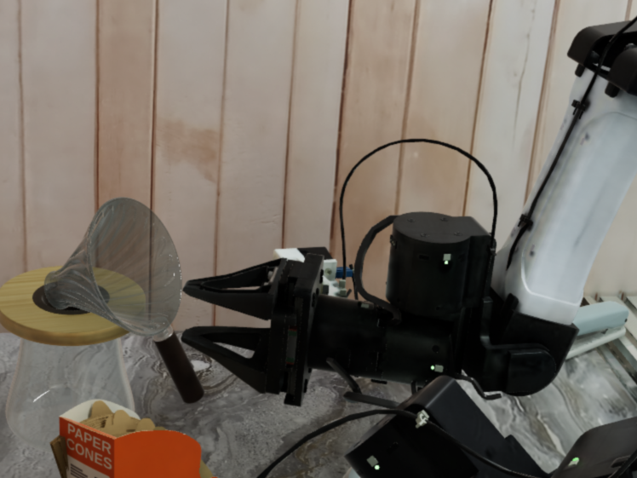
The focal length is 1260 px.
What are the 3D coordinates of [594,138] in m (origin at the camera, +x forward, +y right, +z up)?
(0.900, 0.193, 0.070)

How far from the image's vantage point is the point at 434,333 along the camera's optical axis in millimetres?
929

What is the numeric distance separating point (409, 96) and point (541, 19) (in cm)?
14.9

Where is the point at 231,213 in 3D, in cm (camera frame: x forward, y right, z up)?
(127.5, -8.8, 2.6)

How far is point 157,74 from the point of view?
1204 mm

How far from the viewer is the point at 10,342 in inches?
46.57

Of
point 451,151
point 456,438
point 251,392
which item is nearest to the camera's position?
point 456,438

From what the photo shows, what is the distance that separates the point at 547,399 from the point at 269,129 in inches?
14.58

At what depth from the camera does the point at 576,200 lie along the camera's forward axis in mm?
917

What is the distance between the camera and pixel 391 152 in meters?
1.28

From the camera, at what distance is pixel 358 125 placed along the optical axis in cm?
126.7

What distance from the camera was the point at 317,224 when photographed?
129.8 cm

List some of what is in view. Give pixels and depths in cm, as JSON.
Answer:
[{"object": "ribbed dripper", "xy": [111, 262], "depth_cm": 100.8}]

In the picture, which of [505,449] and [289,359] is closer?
[505,449]

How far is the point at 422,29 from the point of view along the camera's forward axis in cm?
124.0

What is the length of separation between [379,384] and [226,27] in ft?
1.20

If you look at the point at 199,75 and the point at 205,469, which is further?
the point at 199,75

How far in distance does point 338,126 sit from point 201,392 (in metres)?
0.34
